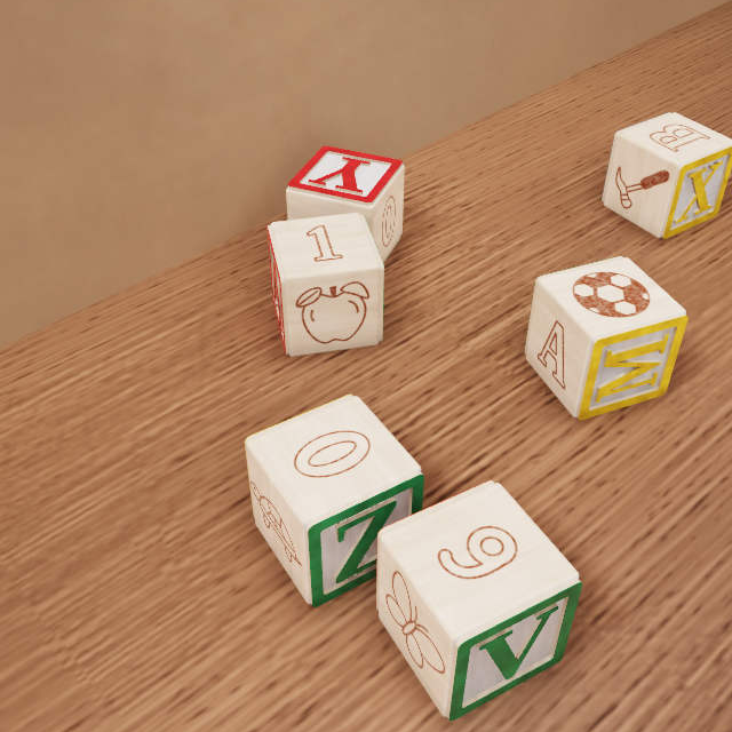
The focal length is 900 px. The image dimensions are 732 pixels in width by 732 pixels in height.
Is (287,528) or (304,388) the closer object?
(287,528)

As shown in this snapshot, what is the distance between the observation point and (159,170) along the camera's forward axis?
0.913ft

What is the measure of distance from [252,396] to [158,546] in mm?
55

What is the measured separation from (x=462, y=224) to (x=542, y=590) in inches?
6.95

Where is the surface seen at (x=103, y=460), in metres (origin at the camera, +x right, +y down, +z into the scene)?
(-0.069, 0.025, 0.235)

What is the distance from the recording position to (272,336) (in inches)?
10.77

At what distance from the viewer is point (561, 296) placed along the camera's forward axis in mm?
240

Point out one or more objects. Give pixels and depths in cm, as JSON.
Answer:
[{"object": "white cube", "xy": [442, 572], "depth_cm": 17.4}]

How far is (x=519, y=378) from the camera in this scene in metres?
0.260

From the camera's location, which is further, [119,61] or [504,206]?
[504,206]

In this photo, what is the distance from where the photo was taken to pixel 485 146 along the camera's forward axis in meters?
0.365

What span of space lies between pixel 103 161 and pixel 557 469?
0.157 meters

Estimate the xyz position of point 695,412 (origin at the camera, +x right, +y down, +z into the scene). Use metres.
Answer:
(0.091, 0.013, 0.250)

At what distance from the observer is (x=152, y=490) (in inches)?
8.97

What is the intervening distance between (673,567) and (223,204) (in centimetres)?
18.3

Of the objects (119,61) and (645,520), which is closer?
(645,520)

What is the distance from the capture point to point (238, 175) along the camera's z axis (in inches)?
11.90

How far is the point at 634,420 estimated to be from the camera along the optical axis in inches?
9.74
